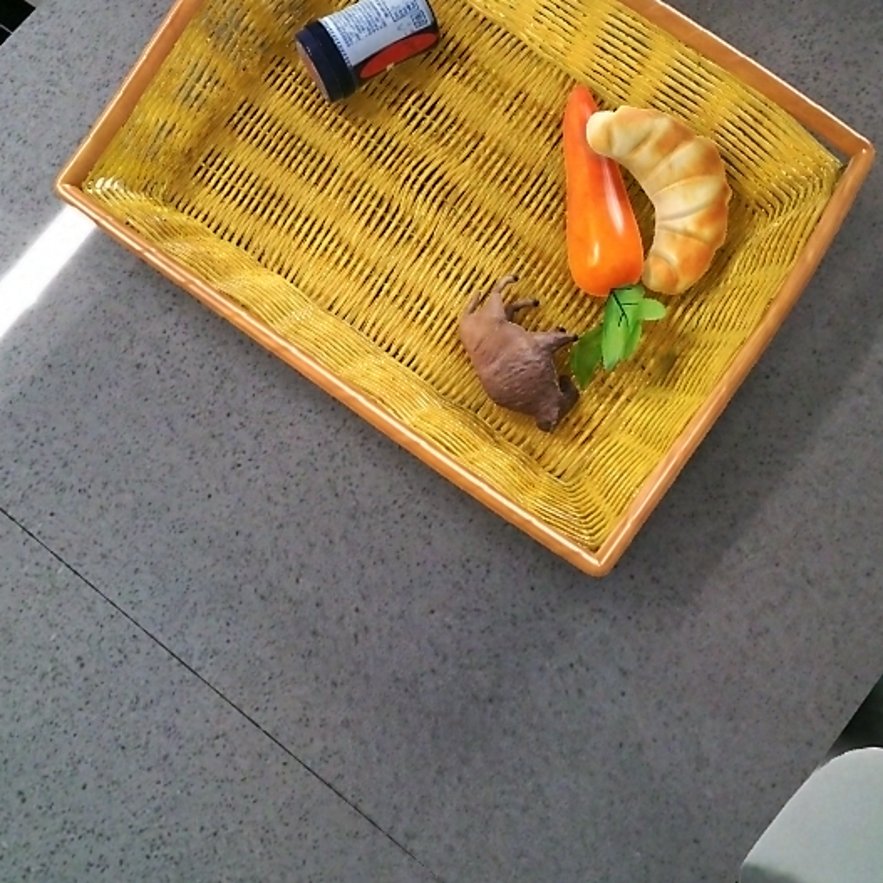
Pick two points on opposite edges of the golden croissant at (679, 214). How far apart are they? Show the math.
Real span ≈ 10.1 cm
Opposite edges: (638, 109), (703, 274)
Span in the image = √((703 - 638)² + (274 - 109)²) = 177 px
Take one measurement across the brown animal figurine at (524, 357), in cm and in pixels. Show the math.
Real span ≈ 8.5 cm
Opposite edges: (470, 303), (573, 406)
Span in the image = √((573 - 470)² + (406 - 303)²) = 146 px
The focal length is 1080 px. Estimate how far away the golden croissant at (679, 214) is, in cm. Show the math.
Depth = focal length × real span / span in the image = 1080 × 10.1 / 177 = 61.6 cm
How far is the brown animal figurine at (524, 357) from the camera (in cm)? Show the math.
Depth = focal length × real span / span in the image = 1080 × 8.5 / 146 = 62.9 cm
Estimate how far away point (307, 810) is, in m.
0.58
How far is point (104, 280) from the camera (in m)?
0.66
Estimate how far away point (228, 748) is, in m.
0.59
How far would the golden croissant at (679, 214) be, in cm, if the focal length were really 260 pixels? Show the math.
Depth = focal length × real span / span in the image = 260 × 10.1 / 177 = 14.8 cm
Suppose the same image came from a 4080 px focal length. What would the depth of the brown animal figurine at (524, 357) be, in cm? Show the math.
Depth = focal length × real span / span in the image = 4080 × 8.5 / 146 = 237.5 cm
